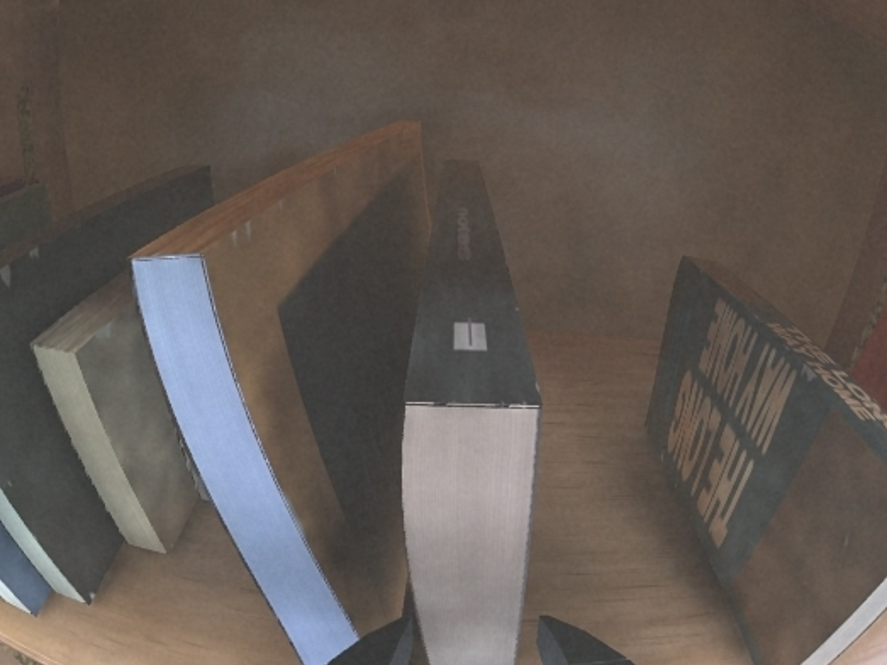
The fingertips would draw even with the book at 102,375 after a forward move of 5.0cm.
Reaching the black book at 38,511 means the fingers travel 15.8cm to the left, 0.2cm up and 2.9cm forward.
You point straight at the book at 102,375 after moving 12.7cm to the left and 4.9cm up.
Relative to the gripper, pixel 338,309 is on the left.
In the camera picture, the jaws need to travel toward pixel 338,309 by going up.
